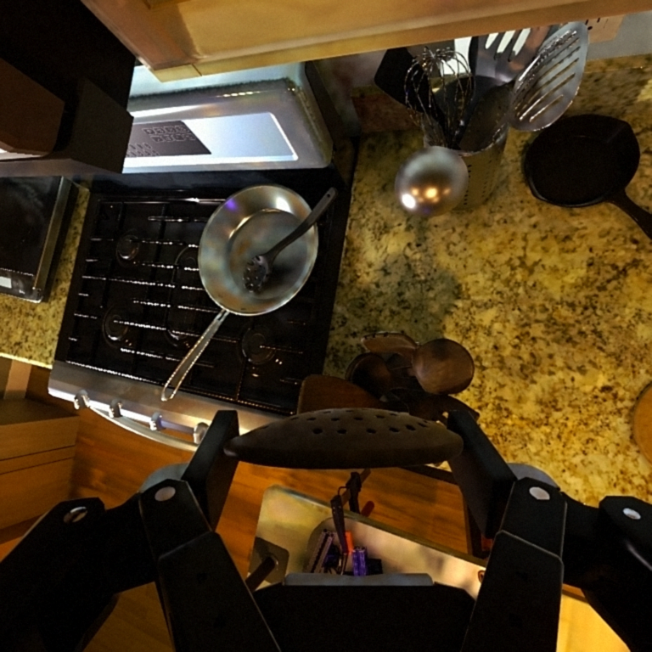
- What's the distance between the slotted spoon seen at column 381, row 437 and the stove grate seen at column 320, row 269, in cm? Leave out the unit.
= 63.4
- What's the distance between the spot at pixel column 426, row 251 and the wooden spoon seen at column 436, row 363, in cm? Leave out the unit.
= 29.3
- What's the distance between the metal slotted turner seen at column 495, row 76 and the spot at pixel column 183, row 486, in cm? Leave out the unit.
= 59.1
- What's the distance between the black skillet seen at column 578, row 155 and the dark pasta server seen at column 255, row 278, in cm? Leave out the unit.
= 62.1
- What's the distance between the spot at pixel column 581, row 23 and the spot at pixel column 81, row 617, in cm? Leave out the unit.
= 58.8
